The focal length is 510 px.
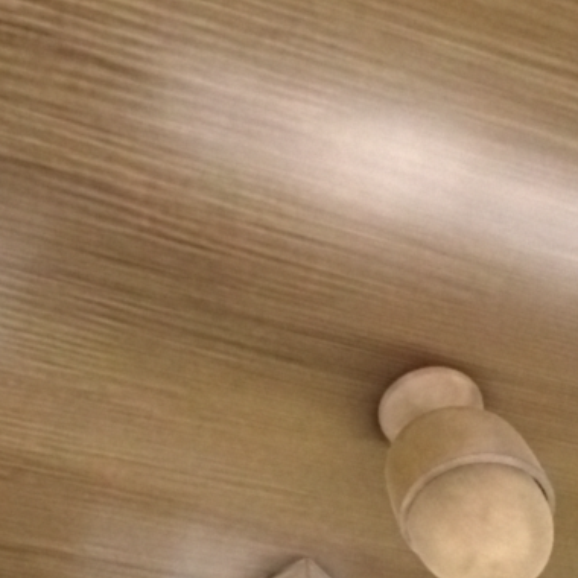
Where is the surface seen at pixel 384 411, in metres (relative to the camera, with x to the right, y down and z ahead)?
(0.038, 0.049, 0.202)

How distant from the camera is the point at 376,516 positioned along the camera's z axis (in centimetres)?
22.9

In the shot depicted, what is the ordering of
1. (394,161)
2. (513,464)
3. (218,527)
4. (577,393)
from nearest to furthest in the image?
(513,464) < (394,161) < (577,393) < (218,527)

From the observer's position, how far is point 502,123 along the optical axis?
16.6 centimetres

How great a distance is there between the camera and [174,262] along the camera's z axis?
18.4 centimetres

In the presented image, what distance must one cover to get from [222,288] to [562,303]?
125 mm

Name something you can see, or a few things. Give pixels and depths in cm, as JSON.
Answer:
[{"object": "wooden ball", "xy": [510, 520], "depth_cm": 13.5}, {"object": "wooden egg cup", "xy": [440, 435], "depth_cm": 15.7}]

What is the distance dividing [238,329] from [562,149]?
0.127m

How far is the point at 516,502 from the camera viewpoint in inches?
5.43

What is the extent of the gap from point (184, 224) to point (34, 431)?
0.375 ft

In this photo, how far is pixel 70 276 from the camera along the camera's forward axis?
18.5cm

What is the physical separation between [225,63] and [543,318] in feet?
0.473

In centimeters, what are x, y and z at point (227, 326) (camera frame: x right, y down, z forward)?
(-2.4, 1.5, 19.3)

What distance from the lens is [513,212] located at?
17.7 cm

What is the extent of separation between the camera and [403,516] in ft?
0.507

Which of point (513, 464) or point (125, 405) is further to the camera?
point (125, 405)

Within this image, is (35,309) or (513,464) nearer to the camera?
(513,464)

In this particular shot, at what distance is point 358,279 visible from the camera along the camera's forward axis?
0.610ft
